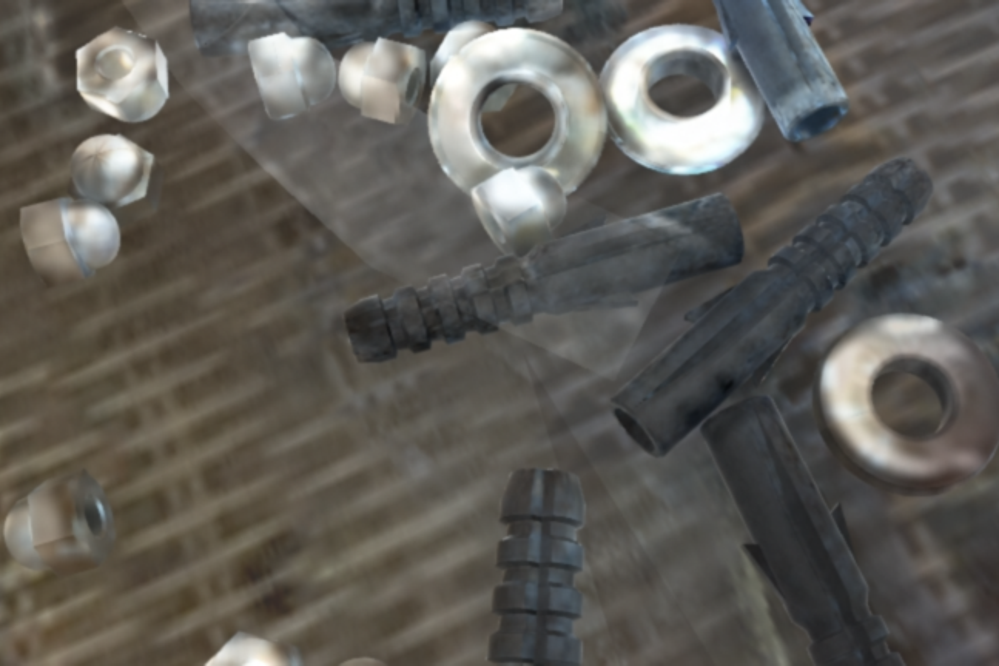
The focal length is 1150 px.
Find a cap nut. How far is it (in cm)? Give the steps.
Location: (60, 532)
Edge pixels: (5, 542), (112, 512)
Size in the image = √((112 - 5)² + (542 - 512)²) = 111 px
Physical size ≈ 1.3 cm
Distance from the camera = focal length × physical size / size in the image = 1150 × 1.3 / 111 = 13.5 cm
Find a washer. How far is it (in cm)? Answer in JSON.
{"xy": [660, 48], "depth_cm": 16.9}
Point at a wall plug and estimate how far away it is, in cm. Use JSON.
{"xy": [534, 504], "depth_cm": 11.5}
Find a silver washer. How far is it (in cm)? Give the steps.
Location: (460, 113)
Edge pixels: (454, 54), (604, 142)
Size in the image = √((604 - 454)² + (142 - 54)²) = 174 px
Physical size ≈ 2.3 cm
Distance from the camera = focal length × physical size / size in the image = 1150 × 2.3 / 174 = 15.2 cm
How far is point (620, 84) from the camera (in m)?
0.167
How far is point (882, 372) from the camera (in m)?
0.150
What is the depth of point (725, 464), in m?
0.142
